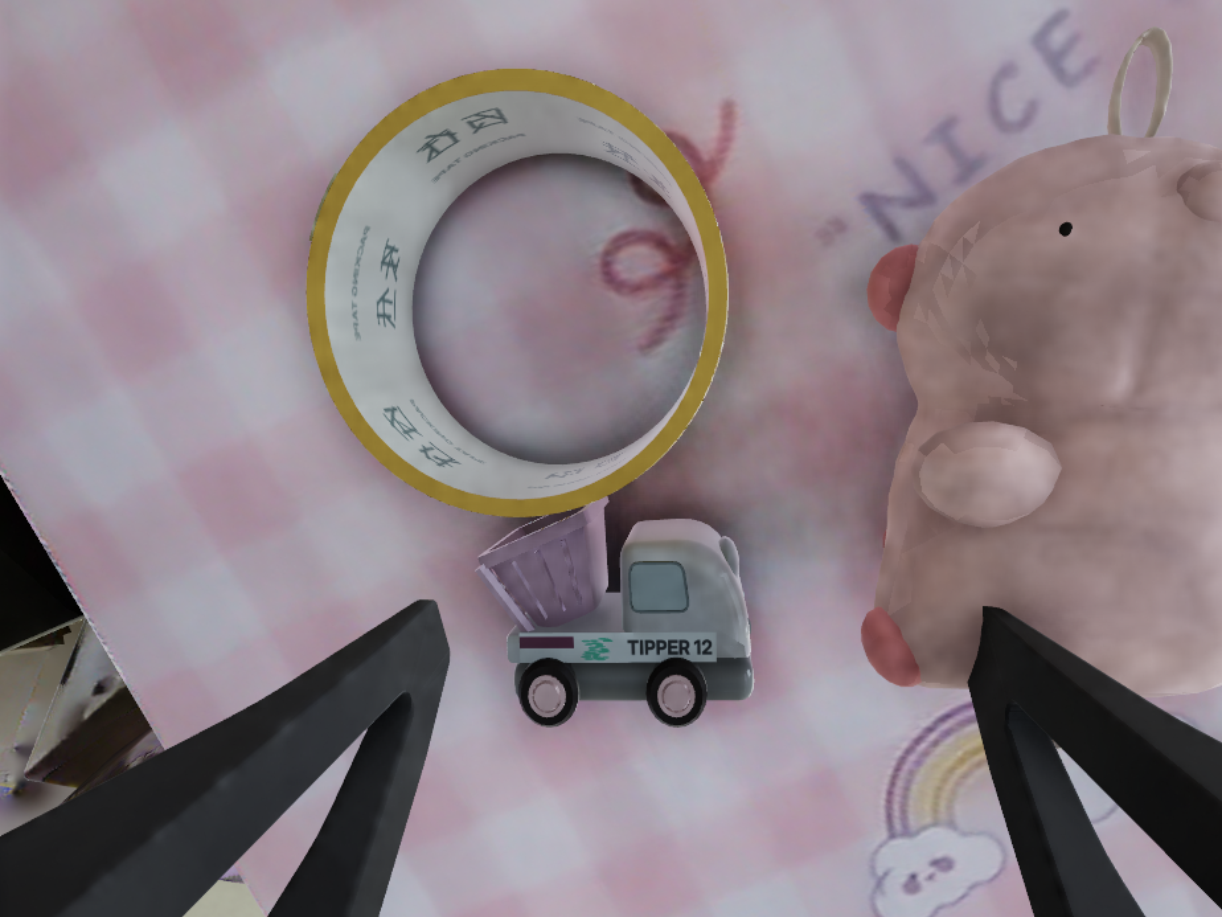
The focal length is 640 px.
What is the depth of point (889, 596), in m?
0.116
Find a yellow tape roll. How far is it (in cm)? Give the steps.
Position in the image: (414, 155)
Edges: (517, 68), (517, 517)
Apparent size = 517 - 68 = 449 px
True size ~ 8.6 cm
Depth = focal length * true size / apparent size = 640 * 8.6 / 449 = 12.3 cm
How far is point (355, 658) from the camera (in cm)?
8.6
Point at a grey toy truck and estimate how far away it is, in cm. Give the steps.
Position in the image: (681, 572)
Edges: (507, 654), (740, 581)
Apparent size = sqrt((740 - 507)**2 + (654 - 581)**2) = 244 px
True size ~ 5.4 cm
Depth = focal length * true size / apparent size = 640 * 5.4 / 244 = 14.2 cm
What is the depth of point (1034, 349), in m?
0.098
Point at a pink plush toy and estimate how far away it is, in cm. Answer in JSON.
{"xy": [1115, 417], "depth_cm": 9.6}
